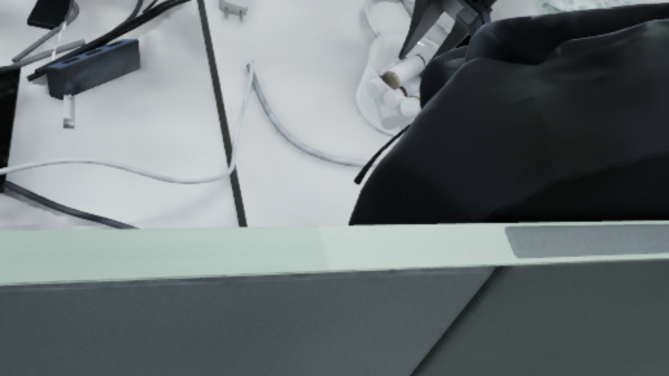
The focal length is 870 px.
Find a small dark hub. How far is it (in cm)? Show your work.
Location: (91, 75)
Edge pixels: (48, 85), (139, 51)
Apparent size = √((139 - 48)² + (85 - 51)²) = 97 px
Physical size ≈ 10.8 cm
Distance = focal length × physical size / apparent size = 870 × 10.8 / 97 = 96.9 cm
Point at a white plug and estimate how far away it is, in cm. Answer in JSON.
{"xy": [237, 4], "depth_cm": 107.3}
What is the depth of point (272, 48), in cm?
106.9
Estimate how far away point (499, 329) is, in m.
0.498
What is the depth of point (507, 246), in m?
0.441
